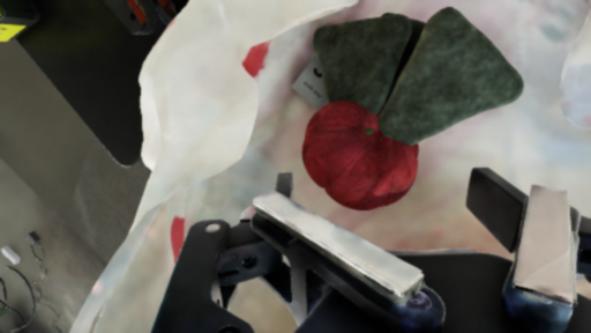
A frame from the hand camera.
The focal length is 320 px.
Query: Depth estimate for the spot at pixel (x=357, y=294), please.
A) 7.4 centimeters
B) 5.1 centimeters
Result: A) 7.4 centimeters
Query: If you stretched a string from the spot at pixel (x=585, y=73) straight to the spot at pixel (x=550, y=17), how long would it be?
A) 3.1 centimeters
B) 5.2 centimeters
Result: B) 5.2 centimeters
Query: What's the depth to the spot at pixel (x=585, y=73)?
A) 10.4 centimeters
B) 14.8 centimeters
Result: B) 14.8 centimeters
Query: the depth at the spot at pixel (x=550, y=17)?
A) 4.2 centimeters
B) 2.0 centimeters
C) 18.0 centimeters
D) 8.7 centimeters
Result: C) 18.0 centimeters
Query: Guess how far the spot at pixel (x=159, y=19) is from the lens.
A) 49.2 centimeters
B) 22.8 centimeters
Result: B) 22.8 centimeters
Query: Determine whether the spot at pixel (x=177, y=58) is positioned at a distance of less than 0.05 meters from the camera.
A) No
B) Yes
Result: A) No
